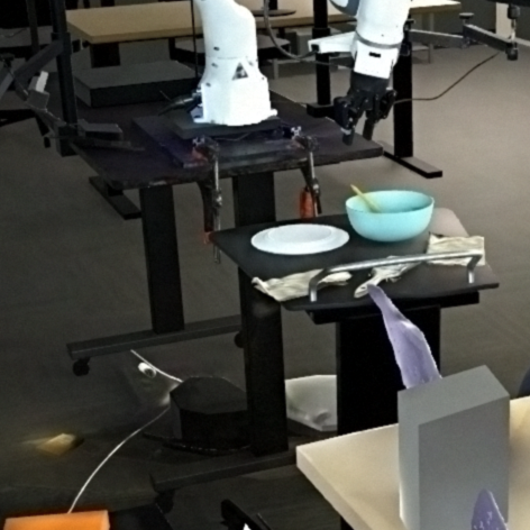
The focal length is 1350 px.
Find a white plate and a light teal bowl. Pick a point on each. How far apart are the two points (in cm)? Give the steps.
White plate: at (314, 234), depth ≈ 264.8 cm
Light teal bowl: at (416, 213), depth ≈ 257.9 cm
Offset across the image ≈ 19.9 cm
Depth offset = 264.8 - 257.9 = 6.9 cm
Total distance = √(offset across the image² + depth offset²) = √(19.9² + 6.9²) = 21.1 cm
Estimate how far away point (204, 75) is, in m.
2.896
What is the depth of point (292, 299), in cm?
234.0
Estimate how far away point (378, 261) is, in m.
2.240
